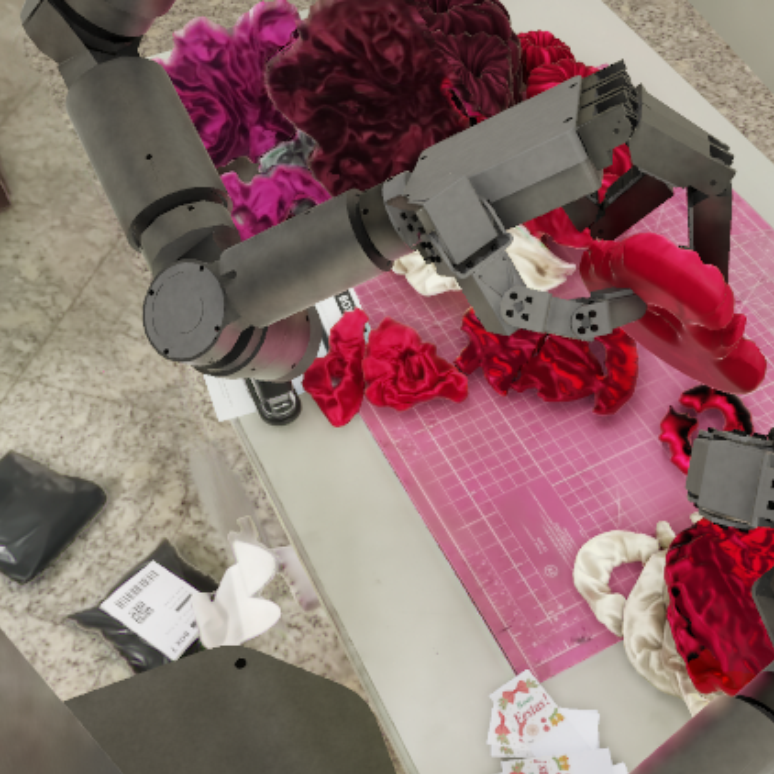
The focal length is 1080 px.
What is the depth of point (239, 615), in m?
1.273
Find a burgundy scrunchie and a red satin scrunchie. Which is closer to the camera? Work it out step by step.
Burgundy scrunchie: pixel (455, 63), depth ≈ 98.2 cm
Red satin scrunchie: pixel (701, 296), depth ≈ 52.1 cm
Depths: 52.1 < 98.2
Answer: red satin scrunchie
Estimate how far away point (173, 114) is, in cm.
70.1
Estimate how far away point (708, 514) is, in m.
0.451
